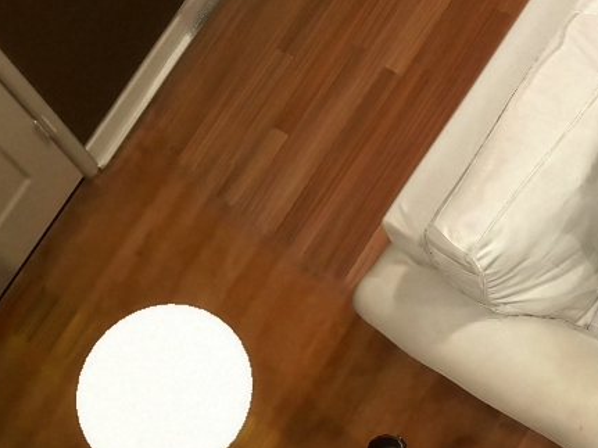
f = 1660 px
Q1. Now determine: the spot at pixel (x=489, y=100) or the spot at pixel (x=246, y=126), which is farther from the camera?
A1. spot at pixel (x=246, y=126)

Q2. camera to the spot at pixel (x=258, y=113) distance pls
Measure in meters. Number only.
A2. 4.36

Q3. the depth at the spot at pixel (x=243, y=282), in meters? Number only.
A3. 4.20

Q4. The spot at pixel (x=246, y=126) to the spot at pixel (x=258, y=113), how far, in meters? Number only.
A4. 0.05

